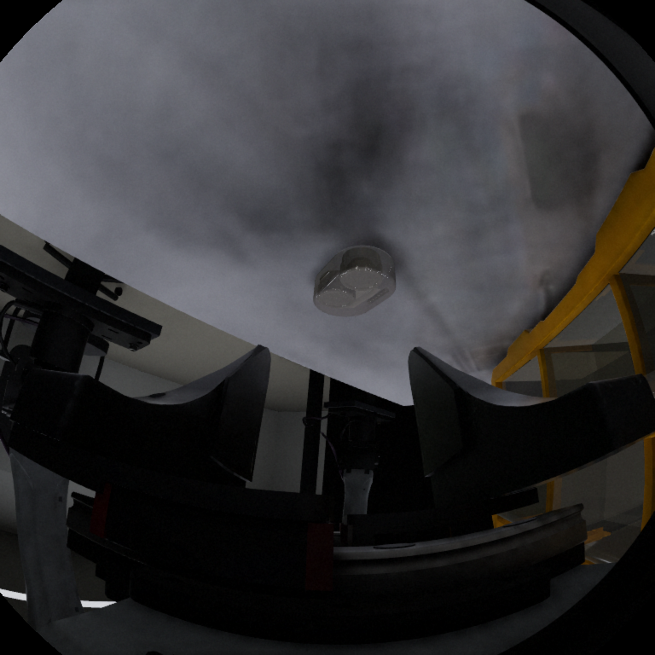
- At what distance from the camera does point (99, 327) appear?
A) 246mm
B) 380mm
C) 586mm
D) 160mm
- A
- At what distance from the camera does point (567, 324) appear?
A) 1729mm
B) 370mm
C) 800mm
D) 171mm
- D
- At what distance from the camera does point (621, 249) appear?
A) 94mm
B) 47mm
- A
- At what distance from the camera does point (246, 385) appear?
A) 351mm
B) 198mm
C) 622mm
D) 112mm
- D
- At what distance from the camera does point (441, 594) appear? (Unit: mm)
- 22mm.
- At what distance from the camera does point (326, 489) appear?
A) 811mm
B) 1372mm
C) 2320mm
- B
